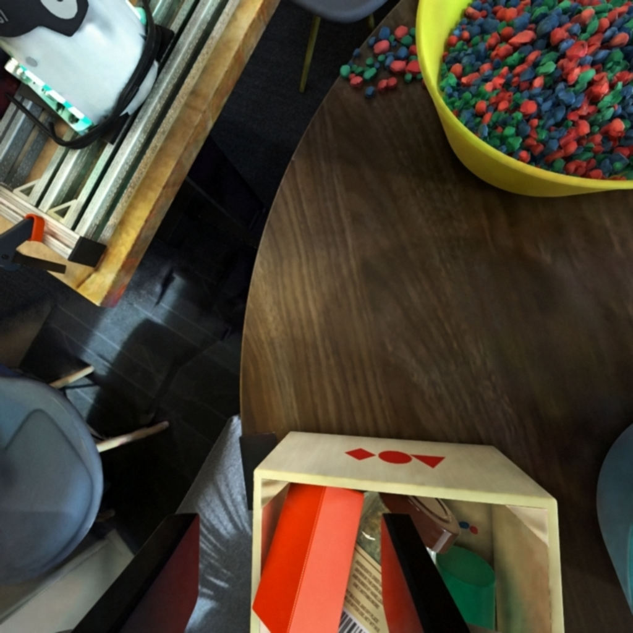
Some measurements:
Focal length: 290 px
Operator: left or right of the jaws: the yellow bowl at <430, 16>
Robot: right
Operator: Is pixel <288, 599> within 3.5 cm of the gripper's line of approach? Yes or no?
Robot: No.
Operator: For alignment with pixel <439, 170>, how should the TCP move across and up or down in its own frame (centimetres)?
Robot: right: 9.3, up: 16.6
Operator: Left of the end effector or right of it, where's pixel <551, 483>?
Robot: right
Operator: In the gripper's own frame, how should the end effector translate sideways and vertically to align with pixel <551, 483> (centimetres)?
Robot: right: 14.6, down: 3.6
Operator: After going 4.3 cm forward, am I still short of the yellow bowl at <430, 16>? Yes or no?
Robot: Yes.
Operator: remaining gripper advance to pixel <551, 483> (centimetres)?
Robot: 10.0
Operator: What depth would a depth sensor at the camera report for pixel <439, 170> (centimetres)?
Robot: 20.0
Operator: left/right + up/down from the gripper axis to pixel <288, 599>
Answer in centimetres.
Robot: left: 0.5, down: 5.8
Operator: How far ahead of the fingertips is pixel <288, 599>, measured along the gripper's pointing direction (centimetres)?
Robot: 5.1
